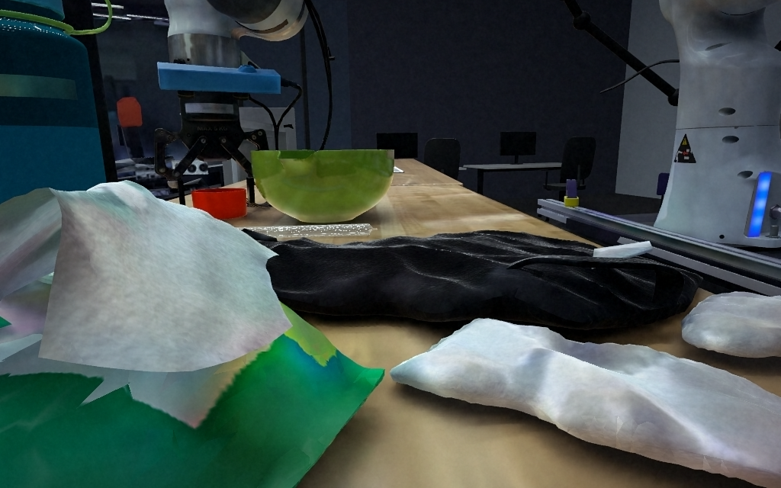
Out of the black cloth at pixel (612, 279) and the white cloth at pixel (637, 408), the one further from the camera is the black cloth.
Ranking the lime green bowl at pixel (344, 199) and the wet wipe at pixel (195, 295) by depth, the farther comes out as the lime green bowl.
